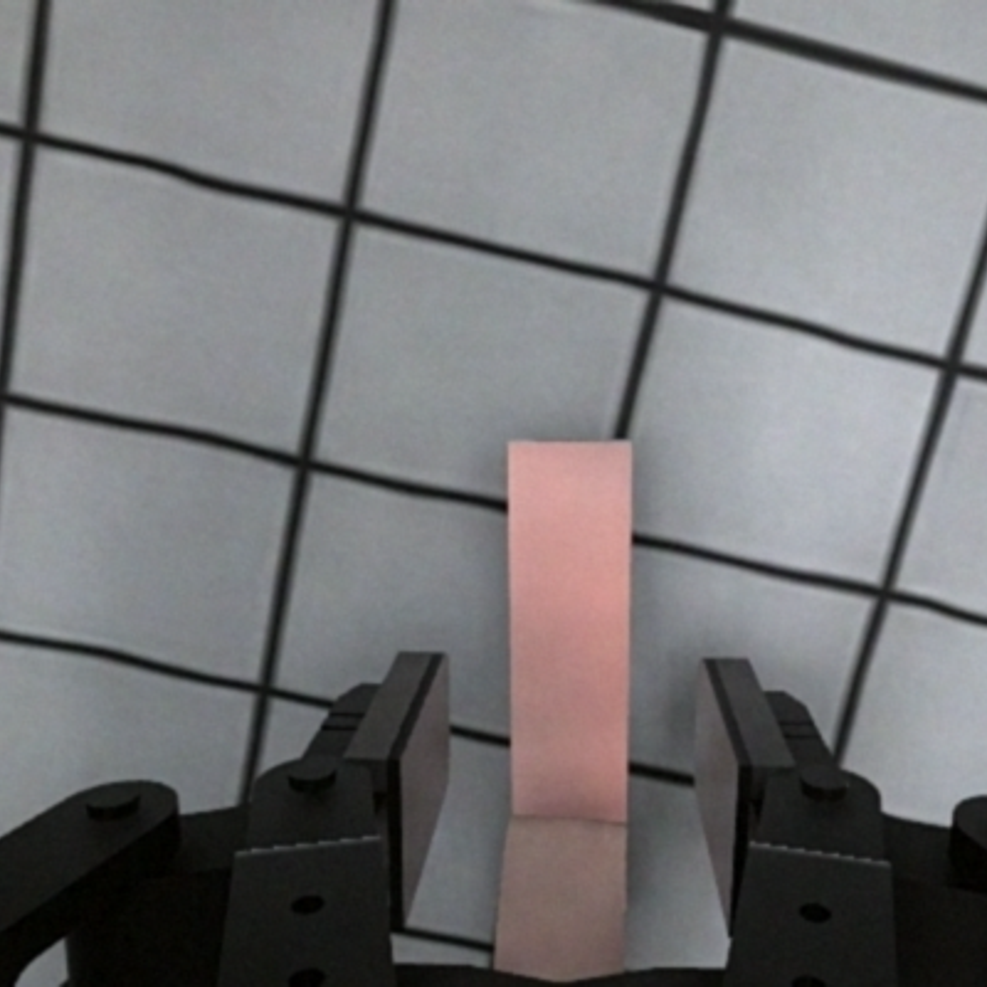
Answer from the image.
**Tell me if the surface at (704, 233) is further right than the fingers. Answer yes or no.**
yes

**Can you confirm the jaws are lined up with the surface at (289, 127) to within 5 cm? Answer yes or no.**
no

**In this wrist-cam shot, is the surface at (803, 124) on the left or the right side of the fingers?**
right

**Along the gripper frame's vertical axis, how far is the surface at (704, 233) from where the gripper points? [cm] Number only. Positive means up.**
7.0

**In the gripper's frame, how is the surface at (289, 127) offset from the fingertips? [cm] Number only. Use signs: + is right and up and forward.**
(-4.0, 8.5, 1.9)

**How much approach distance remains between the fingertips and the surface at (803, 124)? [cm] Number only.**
1.9

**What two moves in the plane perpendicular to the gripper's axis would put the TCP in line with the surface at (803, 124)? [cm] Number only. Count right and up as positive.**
(3.3, 8.5)

